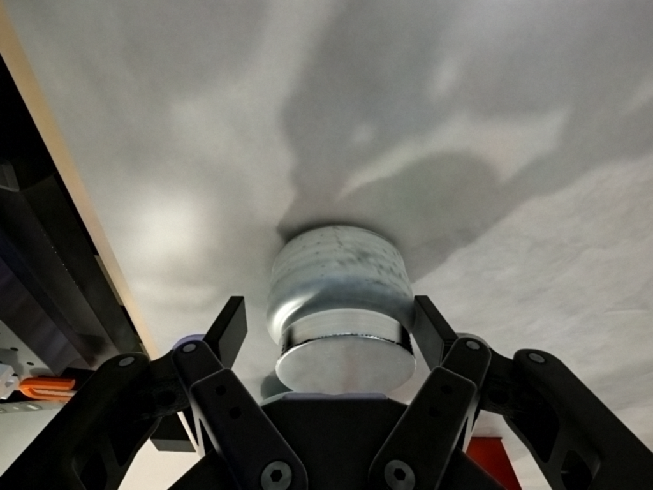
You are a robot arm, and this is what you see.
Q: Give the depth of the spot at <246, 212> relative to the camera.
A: Maybe 14.2 centimetres.
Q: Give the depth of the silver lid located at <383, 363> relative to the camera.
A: Maybe 11.8 centimetres.
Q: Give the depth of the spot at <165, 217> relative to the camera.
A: Maybe 14.4 centimetres.
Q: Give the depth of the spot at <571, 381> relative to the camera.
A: Maybe 8.1 centimetres.
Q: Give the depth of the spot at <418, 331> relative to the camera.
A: Maybe 13.4 centimetres.
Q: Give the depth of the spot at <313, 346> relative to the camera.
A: Maybe 10.9 centimetres.
